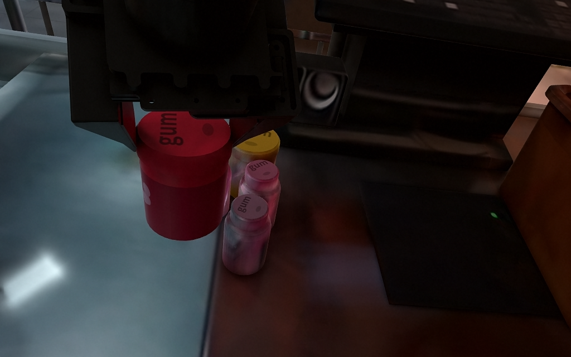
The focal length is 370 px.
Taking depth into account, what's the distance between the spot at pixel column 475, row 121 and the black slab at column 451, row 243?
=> Approximately 26.9 cm
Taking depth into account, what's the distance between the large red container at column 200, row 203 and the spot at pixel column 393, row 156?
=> Approximately 42.5 cm
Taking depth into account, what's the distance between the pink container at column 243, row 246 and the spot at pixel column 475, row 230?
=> Approximately 33.8 cm
